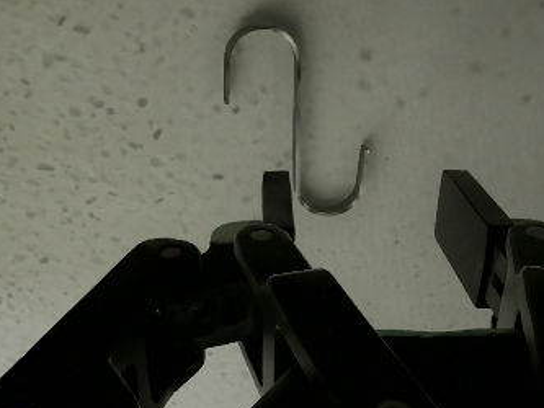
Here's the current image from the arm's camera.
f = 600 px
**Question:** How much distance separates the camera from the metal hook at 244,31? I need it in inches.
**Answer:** 7.4 inches

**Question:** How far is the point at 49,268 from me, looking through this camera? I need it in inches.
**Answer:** 9.0 inches

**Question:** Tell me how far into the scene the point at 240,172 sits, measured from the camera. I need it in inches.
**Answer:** 8.4 inches

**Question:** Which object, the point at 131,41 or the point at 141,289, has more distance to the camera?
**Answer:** The point at 131,41

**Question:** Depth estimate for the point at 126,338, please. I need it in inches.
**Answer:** 3.9 inches

